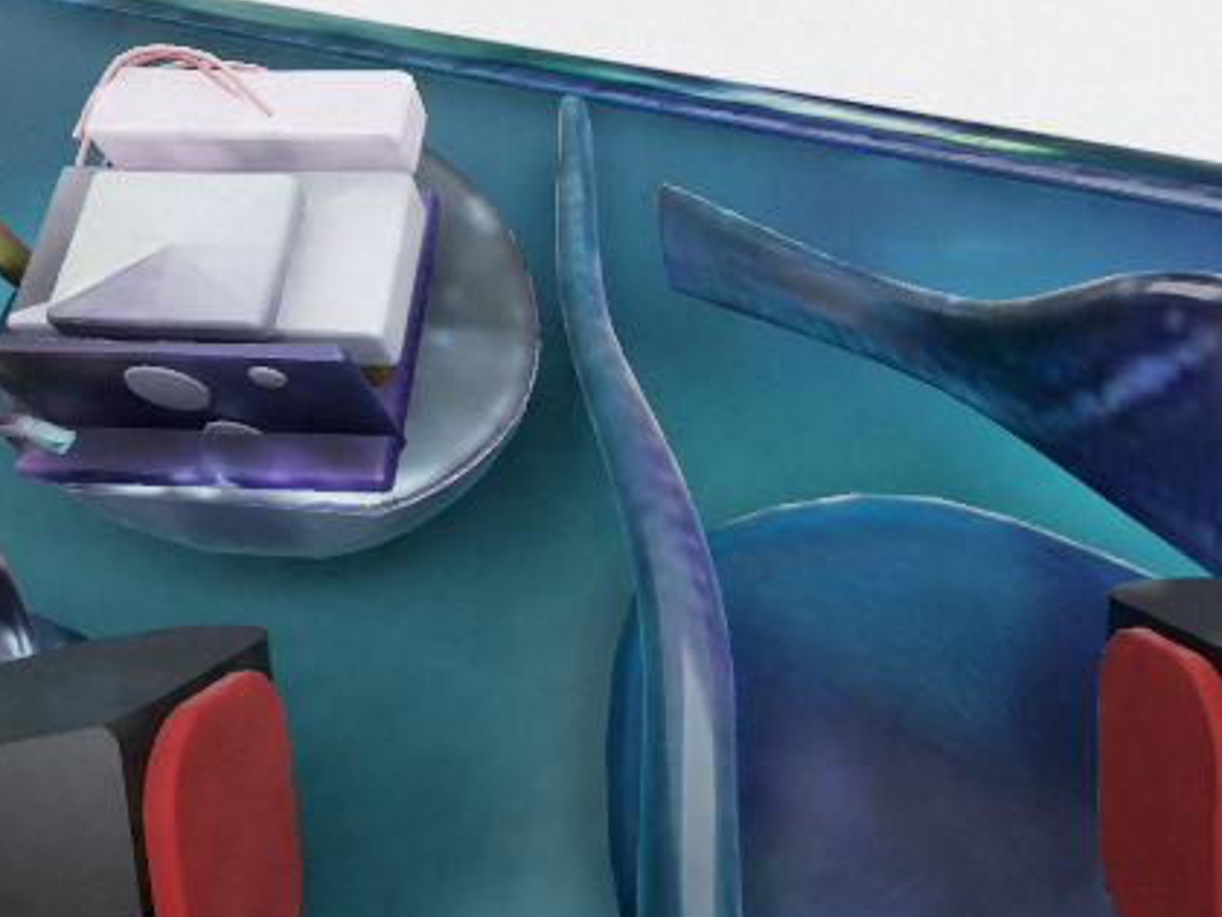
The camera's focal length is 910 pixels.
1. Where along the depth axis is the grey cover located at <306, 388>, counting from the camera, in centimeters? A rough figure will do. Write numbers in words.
Thirteen centimetres.
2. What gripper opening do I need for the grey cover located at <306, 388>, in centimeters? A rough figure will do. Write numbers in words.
Nine centimetres.
